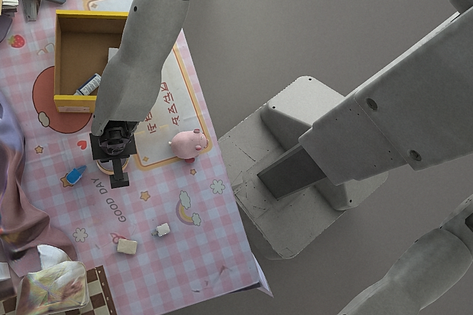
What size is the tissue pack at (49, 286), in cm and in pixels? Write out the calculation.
Physical size ≈ 15.7 cm
Edges: (45, 244), (53, 313)
Size in pixels = √((53 - 45)² + (313 - 244)²) = 69 px
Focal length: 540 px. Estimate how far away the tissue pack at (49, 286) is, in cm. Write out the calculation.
Distance = focal length · physical size / size in pixels = 540 · 15.7 / 69 = 122.9 cm
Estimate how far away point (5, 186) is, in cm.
127.9
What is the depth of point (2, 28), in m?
1.45
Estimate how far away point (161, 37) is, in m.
1.01
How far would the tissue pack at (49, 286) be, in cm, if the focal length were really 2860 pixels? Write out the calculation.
Distance = focal length · physical size / size in pixels = 2860 · 15.7 / 69 = 650.8 cm
